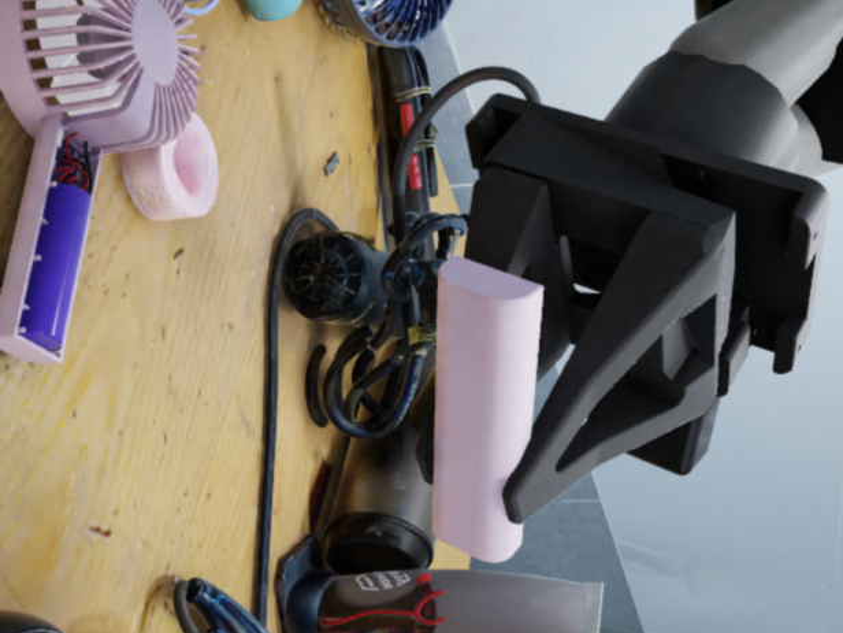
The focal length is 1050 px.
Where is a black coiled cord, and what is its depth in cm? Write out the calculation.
Location: (346, 422)
Opposite edges: (339, 430), (429, 212)
Size in pixels = √((429 - 339)² + (430 - 212)²) = 236 px
Actual size ≈ 12.0 cm
Depth = focal length × actual size / size in pixels = 1050 × 12.0 / 236 = 53.4 cm
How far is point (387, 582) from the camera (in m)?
0.51
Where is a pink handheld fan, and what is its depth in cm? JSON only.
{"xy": [95, 74], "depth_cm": 35.4}
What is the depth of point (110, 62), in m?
0.33
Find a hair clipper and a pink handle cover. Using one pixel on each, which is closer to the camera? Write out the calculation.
Hair clipper: pixel (420, 624), depth ≈ 49.1 cm
Pink handle cover: pixel (501, 340), depth ≈ 22.5 cm
Comparison: 22.5 < 49.1
Answer: pink handle cover
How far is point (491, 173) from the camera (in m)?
0.28
